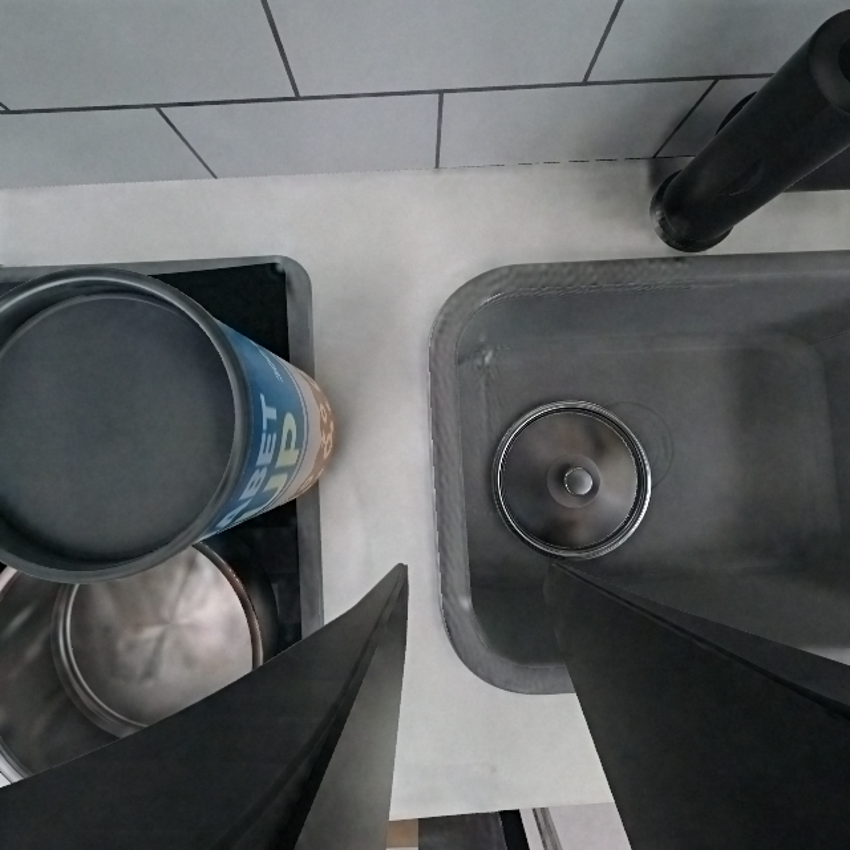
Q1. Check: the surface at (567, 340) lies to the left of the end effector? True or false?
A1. False.

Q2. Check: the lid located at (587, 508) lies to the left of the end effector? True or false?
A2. False.

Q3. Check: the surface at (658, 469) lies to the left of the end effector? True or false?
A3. False.

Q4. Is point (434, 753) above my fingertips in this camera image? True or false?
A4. False.

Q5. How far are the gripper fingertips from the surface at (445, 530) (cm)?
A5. 5.4

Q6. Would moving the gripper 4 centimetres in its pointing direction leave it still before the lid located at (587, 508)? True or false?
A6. True.

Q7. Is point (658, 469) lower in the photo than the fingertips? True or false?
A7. False.

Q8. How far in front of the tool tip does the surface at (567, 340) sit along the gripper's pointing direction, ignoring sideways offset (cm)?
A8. 15.2

